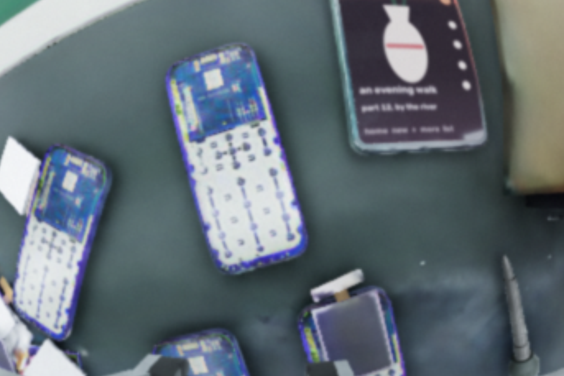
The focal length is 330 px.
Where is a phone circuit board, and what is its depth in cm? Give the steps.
Pixel: (206, 109)
Edge pixels: (187, 172), (282, 145)
Size in the image = √((282 − 187)² + (172 − 145)²) = 99 px
Actual size ≈ 4.9 cm
Depth = focal length × actual size ÷ size in the image = 330 × 4.9 ÷ 99 = 16.3 cm
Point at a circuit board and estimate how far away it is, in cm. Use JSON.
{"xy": [68, 206], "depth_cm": 16.0}
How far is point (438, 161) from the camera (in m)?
0.168
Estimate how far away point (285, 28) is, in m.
0.168
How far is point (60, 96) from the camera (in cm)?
16.9
